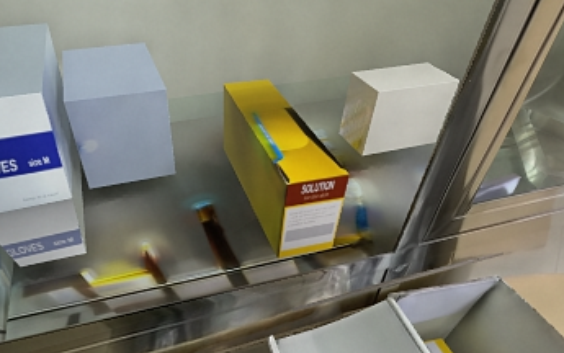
How much farther away does the pale blue box at x=129, y=141 sit than the glove box at x=17, y=66? In mm, please.
67 mm
How far is point x=48, y=200 from me, looking through this camera? In mm, please.
346 mm
Can you tell me whether point x=422, y=44 or point x=110, y=108 is closer to the camera?
point x=110, y=108
Which object has the greater depth, point x=445, y=25 or point x=427, y=82?
point x=445, y=25
How far is point x=365, y=30 from me, looking through this camera? In mm, please.
722 mm
What depth would a depth sensor at the camera report for point x=23, y=347? In mm, please.
263 mm
